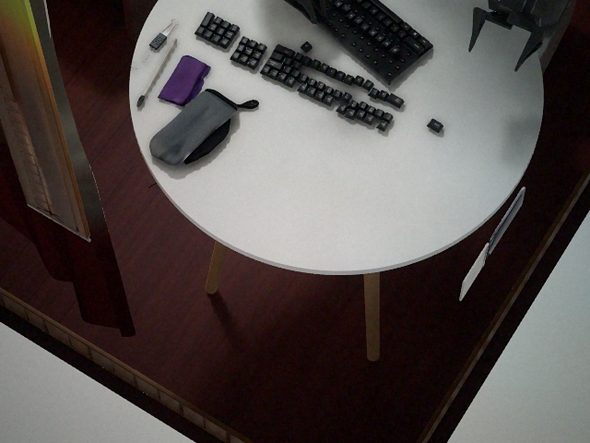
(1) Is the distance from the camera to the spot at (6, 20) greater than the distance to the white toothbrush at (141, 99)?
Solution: No
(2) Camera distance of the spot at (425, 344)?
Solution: Approximately 11.9 feet
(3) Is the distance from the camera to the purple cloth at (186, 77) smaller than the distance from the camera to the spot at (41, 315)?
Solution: Yes
